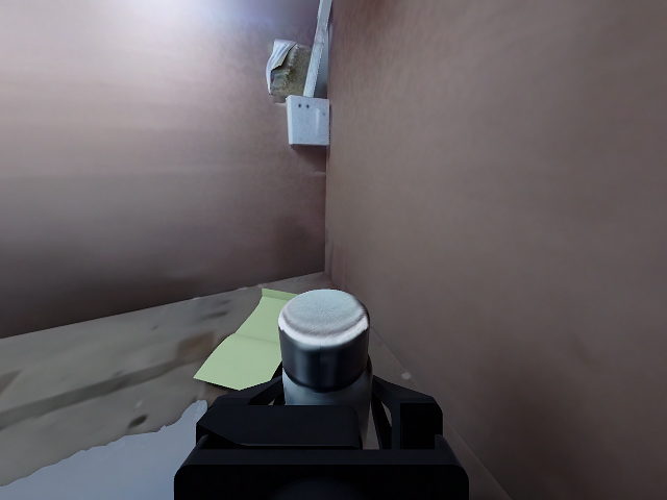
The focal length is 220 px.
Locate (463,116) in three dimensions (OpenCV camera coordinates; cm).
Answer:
(13.1, -13.5, 22.5)

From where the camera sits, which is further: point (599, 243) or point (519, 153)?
point (519, 153)

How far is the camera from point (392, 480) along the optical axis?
77mm

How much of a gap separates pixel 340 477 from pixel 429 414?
52 millimetres

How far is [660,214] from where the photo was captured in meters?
0.129

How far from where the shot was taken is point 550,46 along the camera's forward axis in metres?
0.160

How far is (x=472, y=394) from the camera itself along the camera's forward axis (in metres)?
0.262

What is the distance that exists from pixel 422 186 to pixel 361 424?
25.8cm

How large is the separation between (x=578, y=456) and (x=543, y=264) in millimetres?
157

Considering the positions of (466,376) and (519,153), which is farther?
(466,376)

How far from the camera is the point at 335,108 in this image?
1.525 ft

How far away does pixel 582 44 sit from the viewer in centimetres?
14.7

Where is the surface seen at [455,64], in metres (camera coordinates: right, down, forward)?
(0.123, -0.187, 0.224)

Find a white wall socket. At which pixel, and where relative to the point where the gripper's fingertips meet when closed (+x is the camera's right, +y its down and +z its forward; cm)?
[313, 132], offset (-3.9, -35.7, 29.8)

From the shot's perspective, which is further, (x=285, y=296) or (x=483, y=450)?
(x=285, y=296)

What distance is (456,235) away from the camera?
0.822 ft

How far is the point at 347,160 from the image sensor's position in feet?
1.473

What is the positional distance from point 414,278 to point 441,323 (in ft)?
0.221
